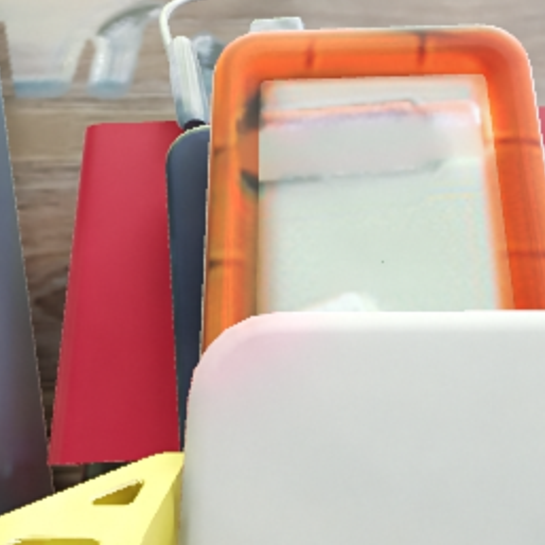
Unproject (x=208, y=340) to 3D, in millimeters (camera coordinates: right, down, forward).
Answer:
(-13, 14, 157)

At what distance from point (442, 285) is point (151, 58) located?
0.569 feet

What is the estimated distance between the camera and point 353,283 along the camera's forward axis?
0.16 metres

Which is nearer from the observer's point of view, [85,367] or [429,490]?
[429,490]

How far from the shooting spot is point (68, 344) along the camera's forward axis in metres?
0.20

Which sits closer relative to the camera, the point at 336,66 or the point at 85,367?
the point at 336,66

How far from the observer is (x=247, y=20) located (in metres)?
0.28

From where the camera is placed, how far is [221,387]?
9.9 cm

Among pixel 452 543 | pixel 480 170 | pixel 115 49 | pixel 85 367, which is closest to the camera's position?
pixel 452 543

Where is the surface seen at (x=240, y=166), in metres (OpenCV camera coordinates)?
(-0.007, -0.025, 0.166)

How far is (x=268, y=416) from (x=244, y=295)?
6.3 cm

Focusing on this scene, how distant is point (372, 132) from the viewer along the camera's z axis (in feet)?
0.55

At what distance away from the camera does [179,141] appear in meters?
0.19

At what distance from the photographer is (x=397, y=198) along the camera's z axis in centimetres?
16.2

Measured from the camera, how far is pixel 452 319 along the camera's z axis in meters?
0.10

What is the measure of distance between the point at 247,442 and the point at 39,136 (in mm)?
209

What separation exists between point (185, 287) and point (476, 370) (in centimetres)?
9.9

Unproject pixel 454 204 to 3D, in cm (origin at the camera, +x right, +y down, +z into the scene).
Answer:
(4.3, -1.6, 16.0)

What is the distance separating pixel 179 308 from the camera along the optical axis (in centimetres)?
18.1

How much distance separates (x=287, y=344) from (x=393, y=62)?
97mm

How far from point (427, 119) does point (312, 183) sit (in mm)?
33

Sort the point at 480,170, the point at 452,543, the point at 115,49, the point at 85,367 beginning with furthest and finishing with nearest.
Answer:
the point at 115,49 → the point at 85,367 → the point at 480,170 → the point at 452,543

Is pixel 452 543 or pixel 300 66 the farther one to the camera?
pixel 300 66
